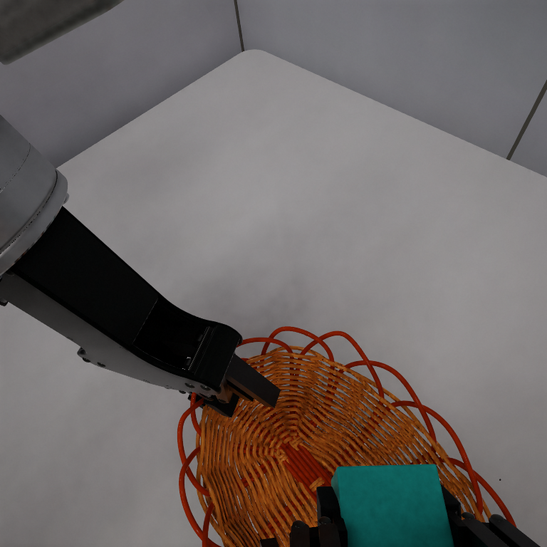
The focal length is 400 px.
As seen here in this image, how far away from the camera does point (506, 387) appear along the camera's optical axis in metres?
0.31

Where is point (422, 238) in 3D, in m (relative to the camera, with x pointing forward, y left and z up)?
(0.390, -0.145, 0.034)

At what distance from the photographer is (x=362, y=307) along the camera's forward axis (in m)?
0.36

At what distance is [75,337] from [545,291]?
0.37 m

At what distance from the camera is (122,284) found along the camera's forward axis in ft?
0.49

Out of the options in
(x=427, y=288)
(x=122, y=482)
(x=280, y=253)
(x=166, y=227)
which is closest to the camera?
(x=122, y=482)

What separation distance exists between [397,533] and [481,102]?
43.8 centimetres

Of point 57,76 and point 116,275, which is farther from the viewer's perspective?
point 57,76

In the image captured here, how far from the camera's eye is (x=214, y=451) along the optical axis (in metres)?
0.22

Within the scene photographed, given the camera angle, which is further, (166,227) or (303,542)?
(166,227)

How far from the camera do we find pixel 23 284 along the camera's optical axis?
125 millimetres

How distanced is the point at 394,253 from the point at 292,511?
0.25 metres

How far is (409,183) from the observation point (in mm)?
431

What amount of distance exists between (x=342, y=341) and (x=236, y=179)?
0.23 m

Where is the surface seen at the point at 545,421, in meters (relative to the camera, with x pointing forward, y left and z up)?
(0.294, -0.199, -0.108)

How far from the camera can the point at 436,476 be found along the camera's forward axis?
0.518 ft

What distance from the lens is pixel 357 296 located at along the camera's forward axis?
363mm
